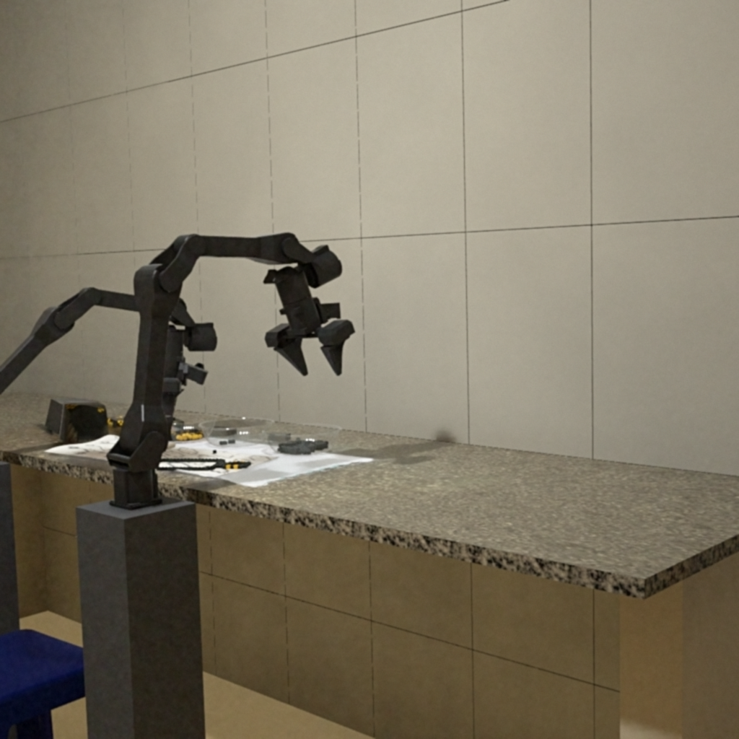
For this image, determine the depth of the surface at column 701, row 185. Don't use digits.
six feet
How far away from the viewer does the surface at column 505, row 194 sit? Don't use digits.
seven feet
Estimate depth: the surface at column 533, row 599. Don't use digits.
seven feet
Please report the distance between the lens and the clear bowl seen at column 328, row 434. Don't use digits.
seven feet
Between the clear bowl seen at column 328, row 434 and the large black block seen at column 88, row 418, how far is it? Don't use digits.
two feet
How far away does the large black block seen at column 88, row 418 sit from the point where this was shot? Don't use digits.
eight feet
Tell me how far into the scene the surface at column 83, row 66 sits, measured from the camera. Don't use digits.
ten feet
